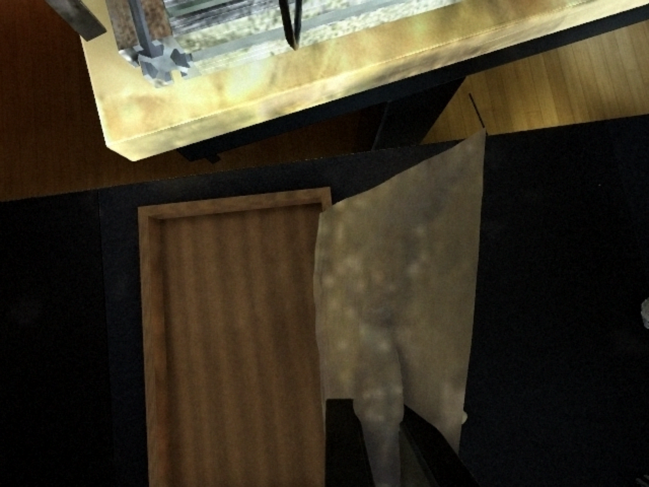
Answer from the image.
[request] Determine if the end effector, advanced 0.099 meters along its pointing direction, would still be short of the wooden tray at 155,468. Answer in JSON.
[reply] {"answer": true}
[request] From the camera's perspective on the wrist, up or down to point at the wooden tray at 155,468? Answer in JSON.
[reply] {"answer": "down"}
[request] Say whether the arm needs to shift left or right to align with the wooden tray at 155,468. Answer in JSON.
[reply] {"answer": "left"}
